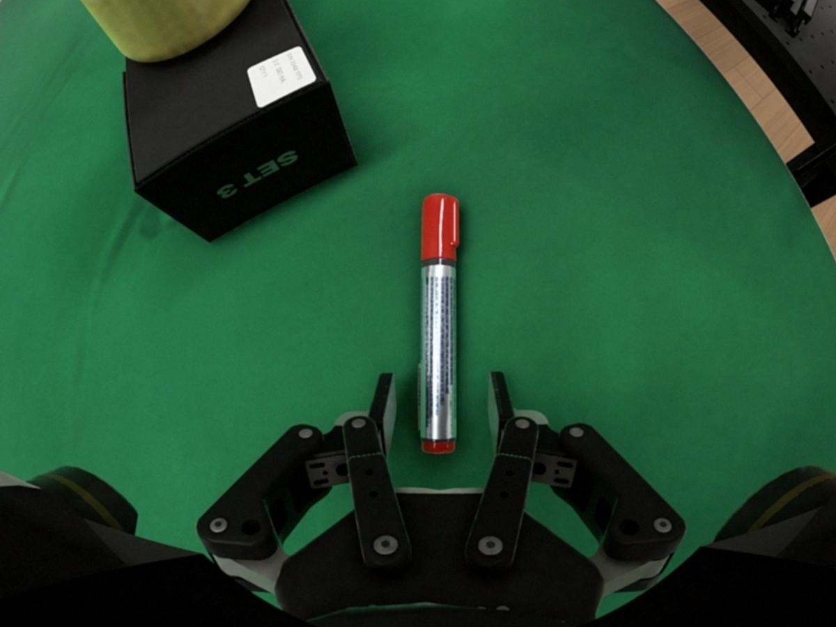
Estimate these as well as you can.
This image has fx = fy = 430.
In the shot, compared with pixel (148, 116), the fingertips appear lower.
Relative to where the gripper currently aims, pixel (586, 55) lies 100 mm to the right and 175 mm up.
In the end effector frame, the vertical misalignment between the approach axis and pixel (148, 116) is 131 mm up.
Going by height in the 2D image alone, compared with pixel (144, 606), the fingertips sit higher.
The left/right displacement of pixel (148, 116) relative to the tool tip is 138 mm to the left.
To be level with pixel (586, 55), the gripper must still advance 132 mm.
